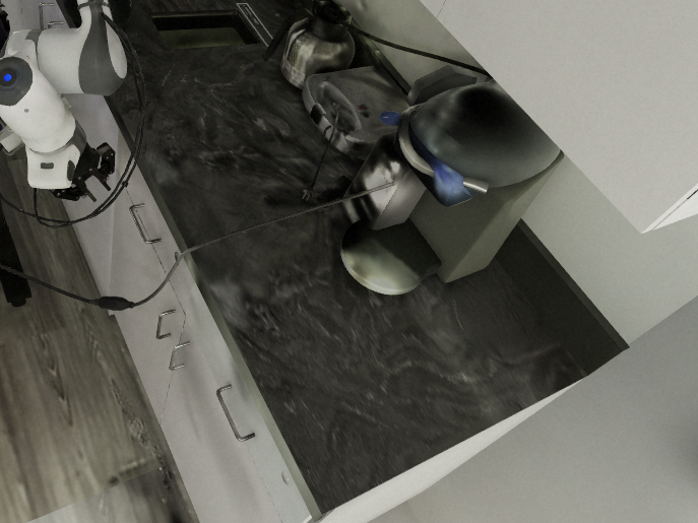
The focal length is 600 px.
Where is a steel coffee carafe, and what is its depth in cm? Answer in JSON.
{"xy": [320, 39], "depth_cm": 132.4}
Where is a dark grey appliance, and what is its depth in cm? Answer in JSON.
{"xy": [468, 136], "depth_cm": 92.6}
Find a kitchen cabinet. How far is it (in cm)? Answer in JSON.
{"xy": [212, 443], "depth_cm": 124.2}
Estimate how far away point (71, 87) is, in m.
0.921
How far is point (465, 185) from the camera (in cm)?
94.4
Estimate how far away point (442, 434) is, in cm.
96.3
